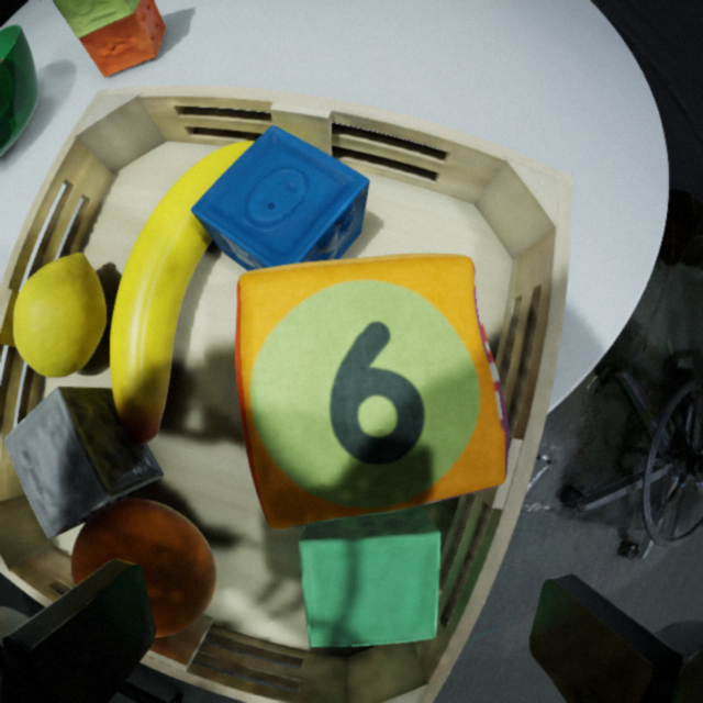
Operator: Distance from camera to the swivel chair seen at 672,453 minus distance to the grey block seen at 60,483: what is it?
1. 14.8 cm
2. 30.8 cm
3. 64.1 cm
4. 7.1 cm
Robot: 3
Operator: Distance from camera to the yellow lemon seen at 59,291 minus distance to the orange cube toy seen at 394,428: what is it?
1. 1.7 cm
2. 3.1 cm
3. 0.9 cm
Robot: 2
Operator: Distance from camera to the spot at 653,286 minus distance to the spot at 488,480: what is it?
1. 89.6 cm
2. 143.6 cm
3. 34.9 cm
4. 55.9 cm
Robot: 1
Operator: Distance from camera to the spot at 600,290 minus distance to the yellow banana seen at 147,378: what is it?
1. 2.4 cm
2. 4.8 cm
Robot: 2
Operator: is the blue block seen at 278,224 closer than 6 cm to the camera
1. Yes
2. No
Robot: 2
Operator: farther from camera: the spot at 310,549 or the orange block seen at 108,47?
1. the orange block seen at 108,47
2. the spot at 310,549
Robot: 1
Operator: From the camera, how far is the spot at 358,23?
1. 5.1 cm
2. 10.5 cm
3. 21.7 cm
4. 44.6 cm
Robot: 3
Operator: How far does the spot at 331,242 lie from the point of view of this shot?
1. 15.0 cm
2. 8.7 cm
Robot: 1
